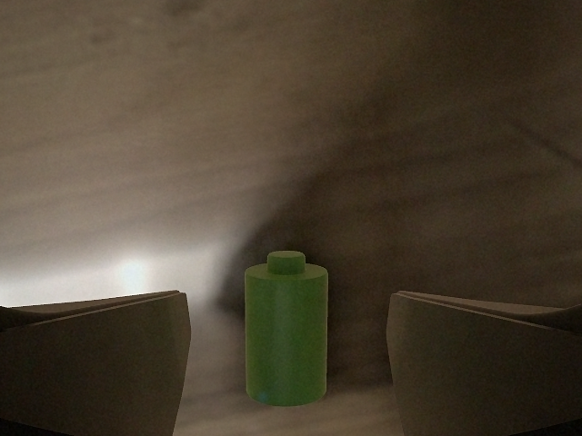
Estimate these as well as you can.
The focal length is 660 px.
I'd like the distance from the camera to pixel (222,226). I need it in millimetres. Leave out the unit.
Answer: 137
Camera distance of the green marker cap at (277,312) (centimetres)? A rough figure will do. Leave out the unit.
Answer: 12
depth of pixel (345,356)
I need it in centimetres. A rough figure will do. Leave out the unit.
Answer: 14
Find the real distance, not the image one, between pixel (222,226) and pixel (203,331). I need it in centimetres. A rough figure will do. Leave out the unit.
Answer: 2
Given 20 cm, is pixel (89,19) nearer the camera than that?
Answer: Yep.
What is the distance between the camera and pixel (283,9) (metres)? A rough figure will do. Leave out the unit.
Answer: 0.13
